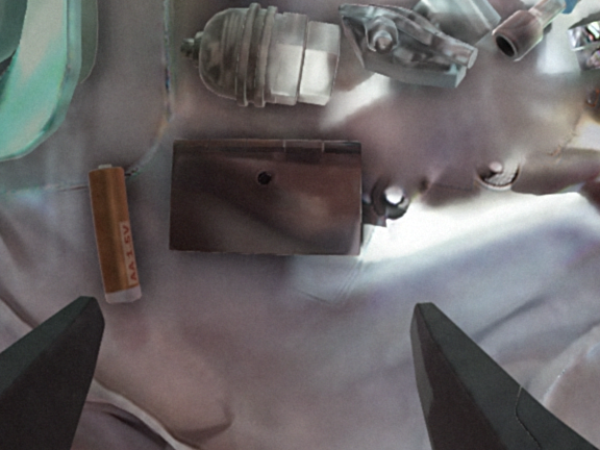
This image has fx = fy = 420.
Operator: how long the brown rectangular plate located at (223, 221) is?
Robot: My estimate is 6.7cm.
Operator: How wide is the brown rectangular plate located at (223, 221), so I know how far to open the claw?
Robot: 4.0cm wide.
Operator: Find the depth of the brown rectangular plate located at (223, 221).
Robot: Approximately 14.4cm.
